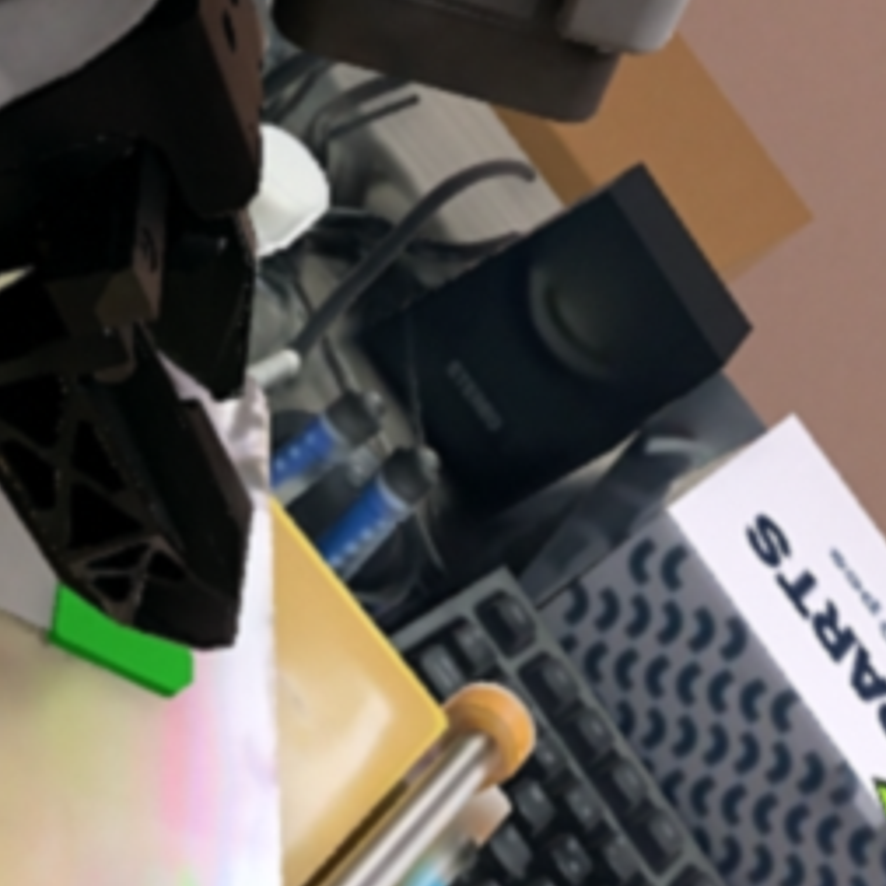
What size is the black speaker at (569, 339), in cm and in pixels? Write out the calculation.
Physical span ~ 12.1 cm
Edge pixels: (421, 430), (706, 257)
Span in the image = sqrt((706 - 421)**2 + (430 - 257)**2) = 333 px
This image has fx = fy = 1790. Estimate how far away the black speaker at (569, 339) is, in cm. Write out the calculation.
Depth = focal length * physical span / span in the image = 1790 * 12.1 / 333 = 65.0 cm
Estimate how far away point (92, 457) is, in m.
0.23
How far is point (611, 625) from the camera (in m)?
0.58
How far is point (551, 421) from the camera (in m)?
0.63
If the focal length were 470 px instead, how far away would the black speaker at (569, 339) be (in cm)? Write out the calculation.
Depth = focal length * physical span / span in the image = 470 * 12.1 / 333 = 17.1 cm
